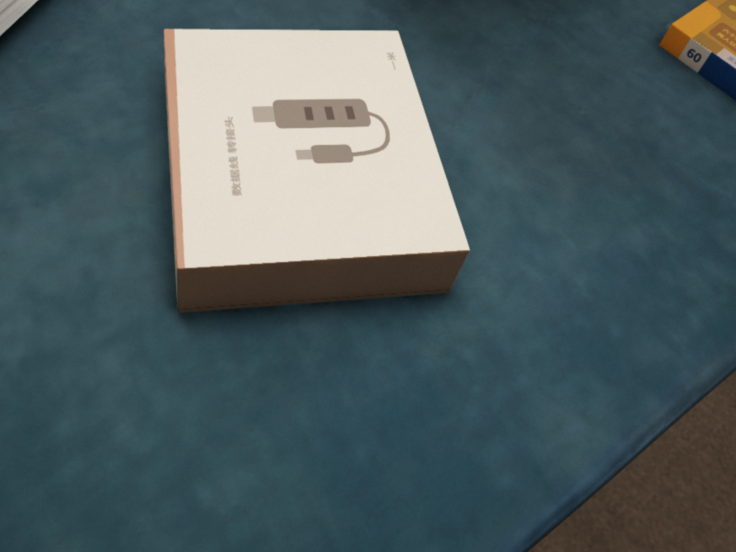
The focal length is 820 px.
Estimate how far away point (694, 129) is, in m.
0.667
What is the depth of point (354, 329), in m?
0.502
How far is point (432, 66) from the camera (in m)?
0.659
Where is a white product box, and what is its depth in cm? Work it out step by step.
Location: (354, 167)
Edge pixels: (170, 170), (439, 156)
Size in pixels = √((439 - 170)² + (170 - 156)²) = 269 px
Physical size ≈ 17.1 cm
Depth = focal length × physical size / size in pixels = 820 × 17.1 / 269 = 52.1 cm
